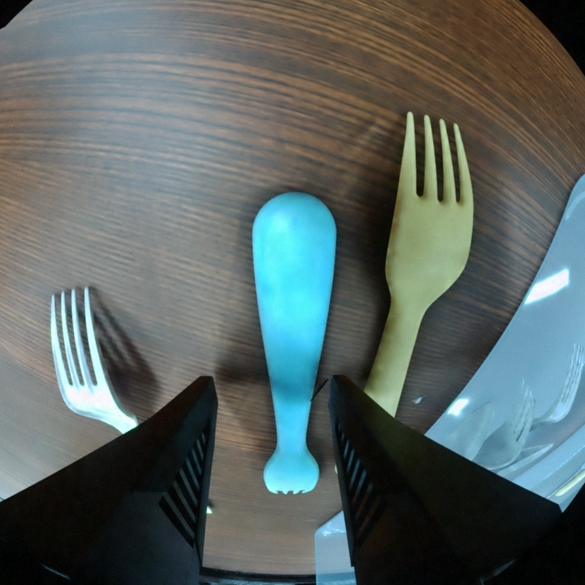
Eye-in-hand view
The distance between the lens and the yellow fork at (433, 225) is 7 cm.
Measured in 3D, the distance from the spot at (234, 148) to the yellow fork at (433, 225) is 5 cm.
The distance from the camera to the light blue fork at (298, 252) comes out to 7 cm.
